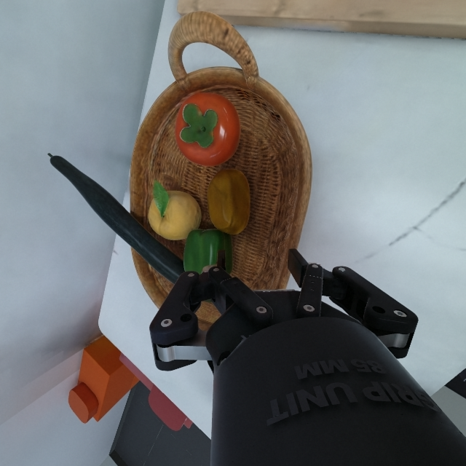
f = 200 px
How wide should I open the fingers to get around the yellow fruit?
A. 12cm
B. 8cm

B. 8cm

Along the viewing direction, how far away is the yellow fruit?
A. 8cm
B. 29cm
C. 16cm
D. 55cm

B. 29cm

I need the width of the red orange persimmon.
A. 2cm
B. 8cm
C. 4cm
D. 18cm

B. 8cm

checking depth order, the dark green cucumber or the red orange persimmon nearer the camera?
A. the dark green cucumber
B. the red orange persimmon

B. the red orange persimmon

